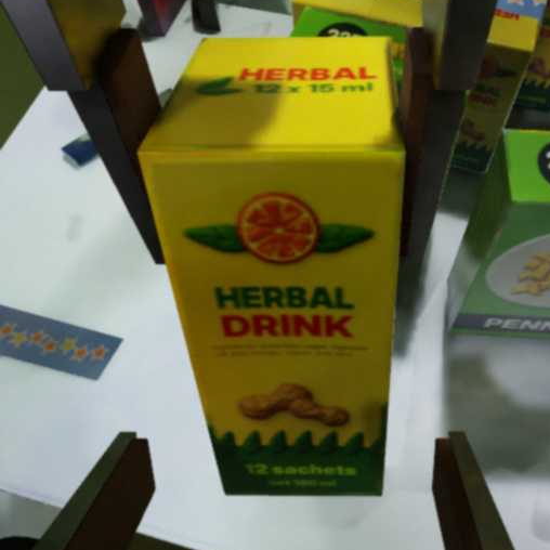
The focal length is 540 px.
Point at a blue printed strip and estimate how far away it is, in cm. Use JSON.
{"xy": [57, 352], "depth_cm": 34.4}
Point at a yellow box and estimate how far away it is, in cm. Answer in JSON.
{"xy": [237, 168], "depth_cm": 9.5}
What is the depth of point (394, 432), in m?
0.32
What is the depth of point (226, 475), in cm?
16.1
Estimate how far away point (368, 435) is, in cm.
14.7
